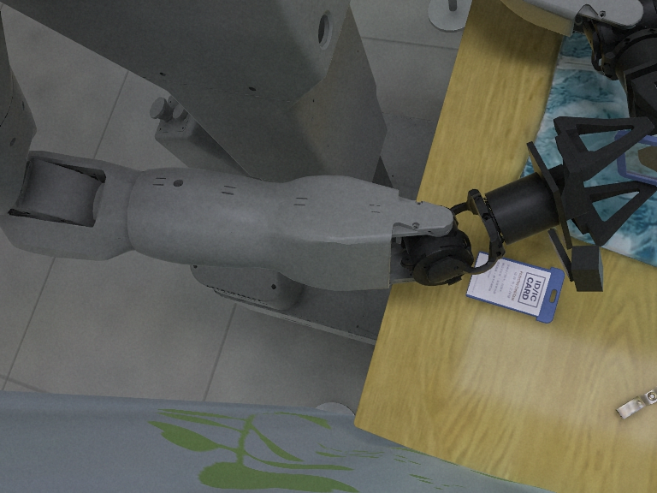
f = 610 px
Prompt: Depth reading at the white card at (497, 282)?
[A] 28.9in [B] 45.4in [C] 18.4in
Response: [A] 28.9in

Prompt: Is the distance from the camera to pixel (25, 264) smaller than the distance from the camera to the blue badge cover at (546, 308)?
[A] No [B] Yes
Response: [A] No

Prompt: Compared with pixel (462, 72), is pixel (384, 294) farther from the camera?
[A] Yes [B] No
Response: [A] Yes

